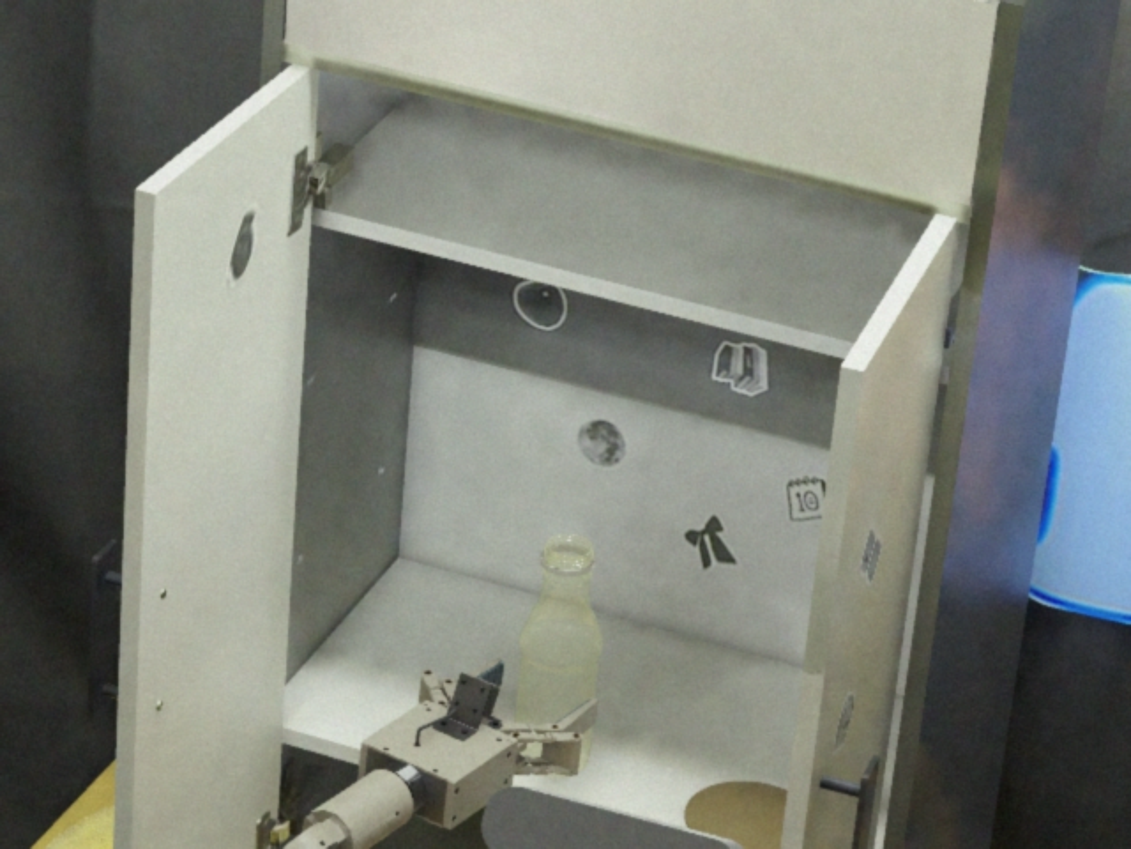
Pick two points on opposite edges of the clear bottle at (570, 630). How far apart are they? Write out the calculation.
Actual size ≈ 5.7 cm
Edges: (523, 627), (600, 632)
Size in the image = √((600 - 523)² + (632 - 627)²) = 77 px
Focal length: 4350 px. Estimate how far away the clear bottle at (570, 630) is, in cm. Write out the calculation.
Distance = focal length · actual size / size in the image = 4350 · 5.7 / 77 = 322.0 cm
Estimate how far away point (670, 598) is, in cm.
341.5
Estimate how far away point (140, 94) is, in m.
3.56
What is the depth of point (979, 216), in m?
2.84
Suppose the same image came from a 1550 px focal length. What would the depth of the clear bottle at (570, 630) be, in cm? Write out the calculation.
Distance = focal length · actual size / size in the image = 1550 · 5.7 / 77 = 114.7 cm
